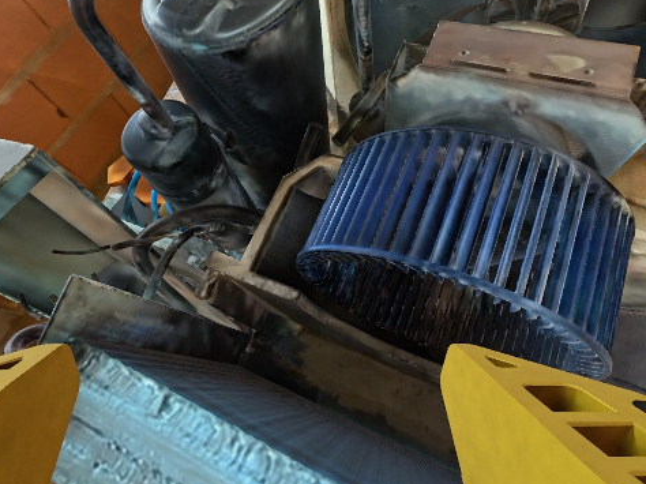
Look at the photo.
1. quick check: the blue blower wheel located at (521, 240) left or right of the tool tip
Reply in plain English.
Easy: right.
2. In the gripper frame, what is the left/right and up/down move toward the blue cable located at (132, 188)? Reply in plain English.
The alignment correction needed for the blue cable located at (132, 188) in the end effector's frame is 11.9 centimetres left and 5.2 centimetres down.
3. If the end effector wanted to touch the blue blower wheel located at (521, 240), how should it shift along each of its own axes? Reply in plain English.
Go 14.1 centimetres right, 4.0 centimetres down and 12.1 centimetres forward.
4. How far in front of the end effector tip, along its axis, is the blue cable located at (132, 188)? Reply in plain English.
About 23.7 centimetres along the axis.
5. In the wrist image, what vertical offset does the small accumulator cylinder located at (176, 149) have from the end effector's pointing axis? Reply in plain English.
It's 0.3 centimetres up.
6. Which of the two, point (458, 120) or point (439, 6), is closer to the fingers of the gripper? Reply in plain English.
My pick is point (458, 120).
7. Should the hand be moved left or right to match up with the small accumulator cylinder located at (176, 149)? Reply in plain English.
Easy: left.
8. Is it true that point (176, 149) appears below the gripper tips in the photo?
No.
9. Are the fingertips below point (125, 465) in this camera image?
No.
